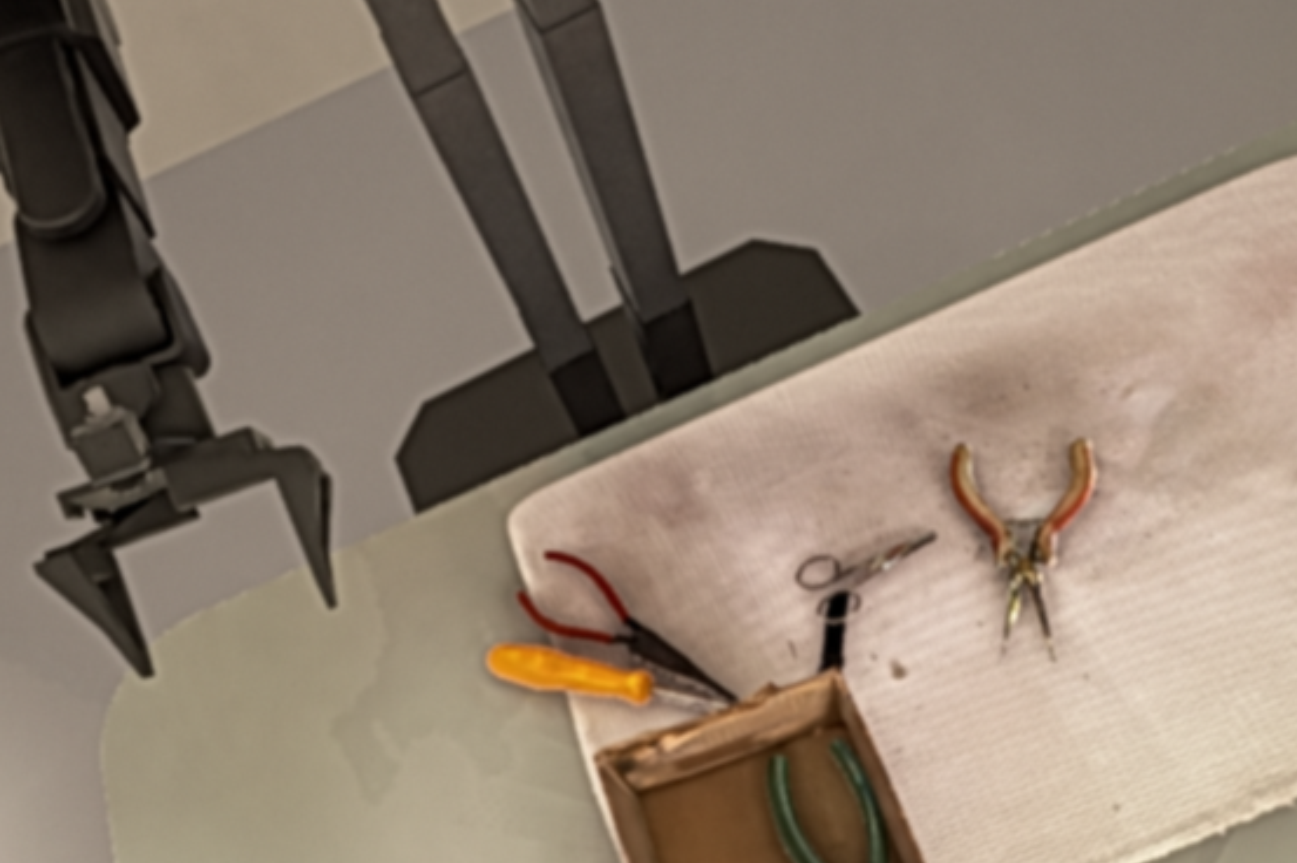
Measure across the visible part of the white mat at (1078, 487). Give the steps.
Real span: about 36.6 cm
Edge pixels: (990, 288), (1229, 825)
Span in pixels = sqrt((1229 - 990)^2 + (825 - 288)^2) = 588 px
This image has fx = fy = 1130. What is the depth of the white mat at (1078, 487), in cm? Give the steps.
Depth = focal length * real span / span in pixels = 1130 * 36.6 / 588 = 70.3 cm
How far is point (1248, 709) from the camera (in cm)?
60.5
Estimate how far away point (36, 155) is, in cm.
59.9
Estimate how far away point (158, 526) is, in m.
0.615
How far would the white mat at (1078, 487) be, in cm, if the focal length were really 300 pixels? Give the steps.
Depth = focal length * real span / span in pixels = 300 * 36.6 / 588 = 18.7 cm
